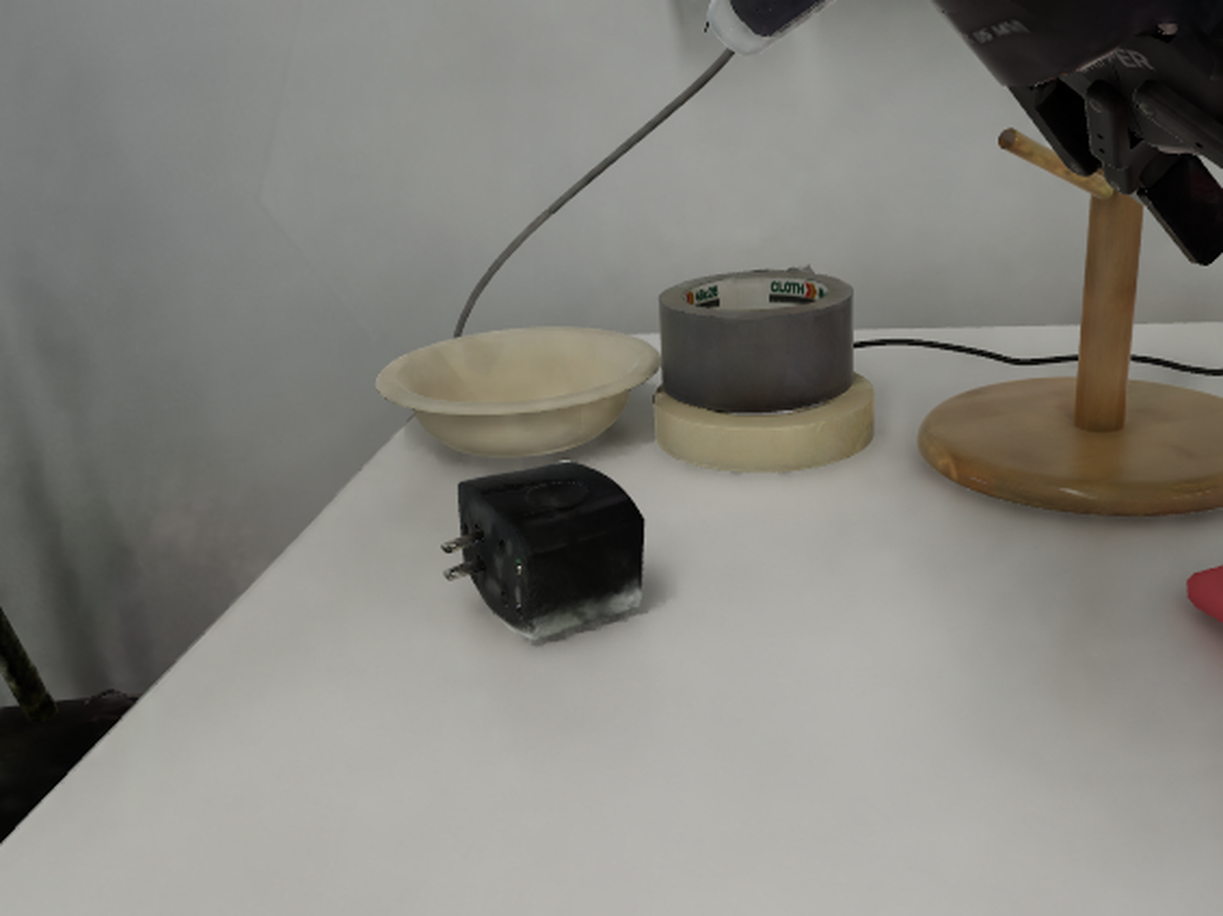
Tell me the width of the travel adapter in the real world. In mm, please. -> about 82 millimetres
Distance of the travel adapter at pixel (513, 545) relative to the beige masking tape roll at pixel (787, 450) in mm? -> about 201 millimetres
